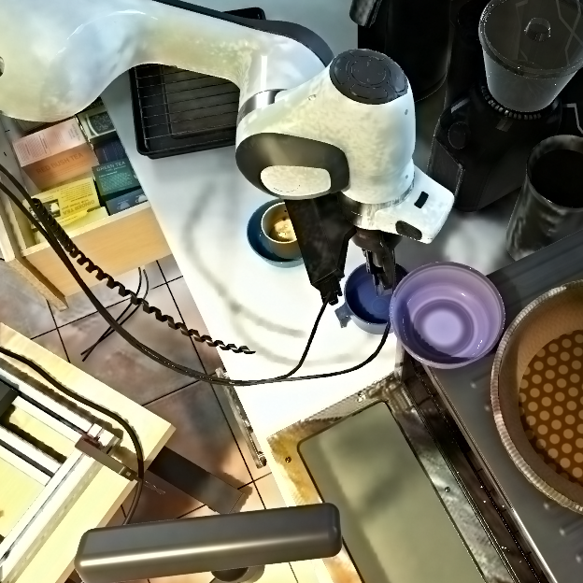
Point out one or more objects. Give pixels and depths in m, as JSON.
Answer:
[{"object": "red bush tea box", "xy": [41, 160], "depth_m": 1.340}, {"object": "dark metallic container", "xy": [558, 183], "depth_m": 0.919}, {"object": "coffee grinder", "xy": [480, 158], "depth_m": 0.919}, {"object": "light purple bowl", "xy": [447, 316], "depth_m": 0.655}]

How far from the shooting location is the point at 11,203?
1237mm

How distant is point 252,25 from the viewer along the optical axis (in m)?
0.673

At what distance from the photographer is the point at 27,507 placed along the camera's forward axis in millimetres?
1045

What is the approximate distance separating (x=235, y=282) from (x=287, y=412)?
0.755 feet

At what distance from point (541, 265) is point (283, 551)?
44.5 cm

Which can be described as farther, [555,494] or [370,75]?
[370,75]

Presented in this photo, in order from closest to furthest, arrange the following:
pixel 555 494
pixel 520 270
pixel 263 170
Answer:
pixel 555 494 < pixel 263 170 < pixel 520 270

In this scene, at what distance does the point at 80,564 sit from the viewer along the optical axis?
0.407 m

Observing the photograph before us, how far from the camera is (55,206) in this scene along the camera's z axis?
128.1cm

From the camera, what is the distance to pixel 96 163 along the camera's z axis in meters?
1.400

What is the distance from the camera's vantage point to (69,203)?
1280mm

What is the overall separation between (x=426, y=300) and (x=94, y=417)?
2.235ft

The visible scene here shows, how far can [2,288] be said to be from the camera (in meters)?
2.188

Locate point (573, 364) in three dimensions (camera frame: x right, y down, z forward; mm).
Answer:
(294, 76, 609)

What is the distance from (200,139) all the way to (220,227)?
180mm

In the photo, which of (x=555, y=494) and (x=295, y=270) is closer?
(x=555, y=494)

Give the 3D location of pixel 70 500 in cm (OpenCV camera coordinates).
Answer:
(-34.7, 33.8, 102.6)
